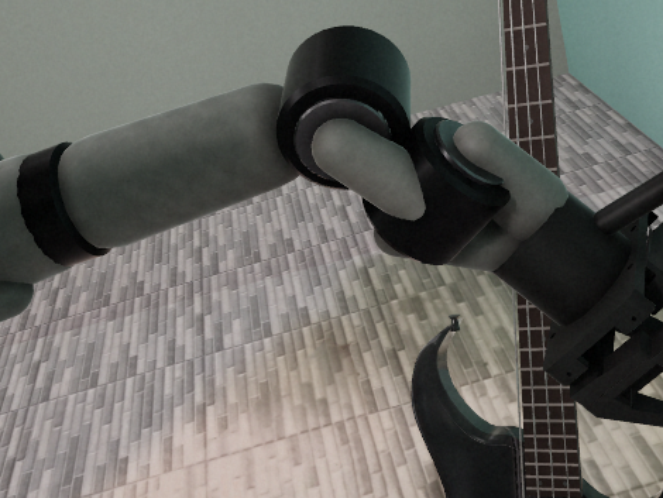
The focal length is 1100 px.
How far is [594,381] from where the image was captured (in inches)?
21.13

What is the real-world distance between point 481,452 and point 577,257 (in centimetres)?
65.9

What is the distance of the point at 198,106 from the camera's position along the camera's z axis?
1.784 feet

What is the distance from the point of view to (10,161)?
57.7 centimetres

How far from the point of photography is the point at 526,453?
1131 mm

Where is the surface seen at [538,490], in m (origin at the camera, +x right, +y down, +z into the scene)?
(0.210, 0.246, 1.128)

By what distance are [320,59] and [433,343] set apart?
2.250 feet

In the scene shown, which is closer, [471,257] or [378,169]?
[378,169]

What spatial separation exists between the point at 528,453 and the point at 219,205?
67.3cm

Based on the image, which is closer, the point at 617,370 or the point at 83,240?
the point at 617,370

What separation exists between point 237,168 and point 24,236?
120 mm

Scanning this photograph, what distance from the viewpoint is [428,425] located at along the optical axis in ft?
3.883

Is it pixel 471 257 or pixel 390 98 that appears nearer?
pixel 390 98

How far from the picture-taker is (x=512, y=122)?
108.2cm

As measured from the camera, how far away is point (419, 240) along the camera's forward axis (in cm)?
51.9

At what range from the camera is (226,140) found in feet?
1.737

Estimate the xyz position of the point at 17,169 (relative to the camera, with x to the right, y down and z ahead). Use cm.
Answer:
(-16.3, -4.1, 56.8)

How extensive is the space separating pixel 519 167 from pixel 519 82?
22.55 inches

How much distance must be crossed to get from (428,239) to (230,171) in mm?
102

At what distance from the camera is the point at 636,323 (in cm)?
51.7

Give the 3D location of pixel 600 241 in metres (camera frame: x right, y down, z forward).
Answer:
(0.133, -0.004, 0.544)
